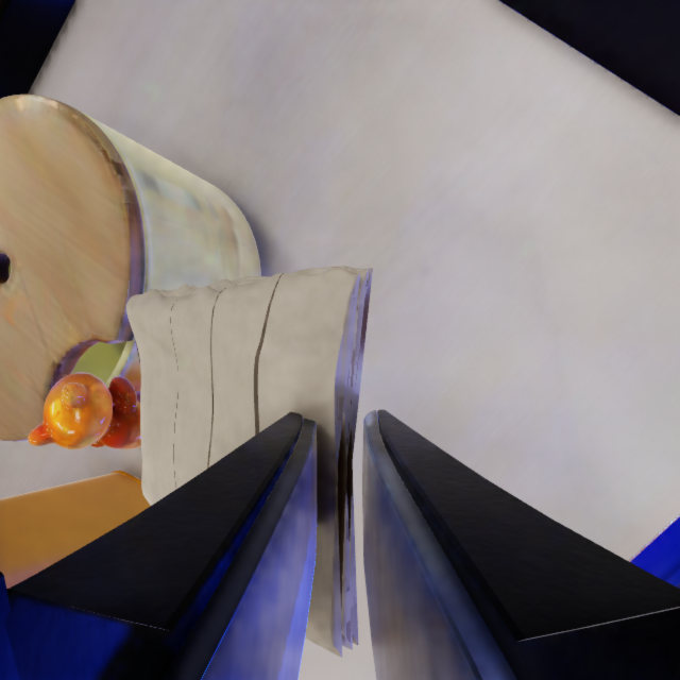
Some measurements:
Query: what is distance of the spot at column 337, row 532 to the camera
[centimetres] Roughly is fine.
Result: 9cm
Query: I want to know how far the spot at column 573, row 341 is from the camera. [centimetres] Roughly is fine.
Result: 20cm
Query: Could you figure out which of the spot at column 631, row 669 and the spot at column 621, row 279 is farther away?
Result: The spot at column 621, row 279
Query: depth of the spot at column 65, row 436
[centimetres] Roughly is fine.
Result: 17cm
